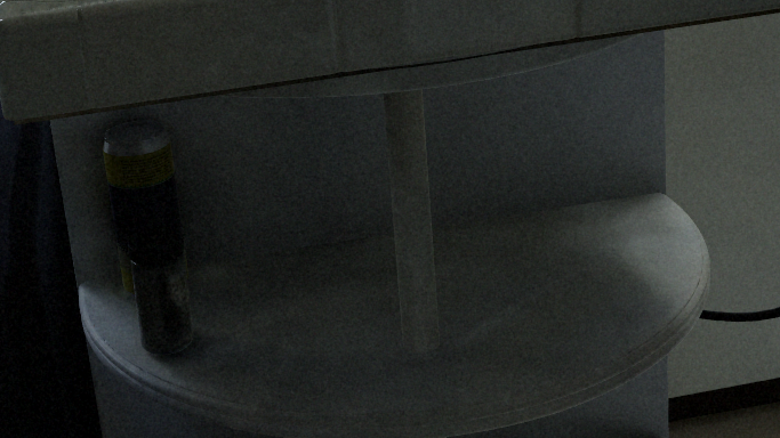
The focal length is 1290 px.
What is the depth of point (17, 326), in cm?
128.1
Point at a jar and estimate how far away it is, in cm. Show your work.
Pixel: (167, 315)
Opposite edges: (136, 308), (189, 301)
Size in the image = sqrt((189 - 136)^2 + (308 - 301)^2) = 53 px
Physical size: about 4.2 cm
Distance from the camera = focal length * physical size / size in the image = 1290 * 4.2 / 53 = 102.2 cm
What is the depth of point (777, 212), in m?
1.79
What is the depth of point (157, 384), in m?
0.98
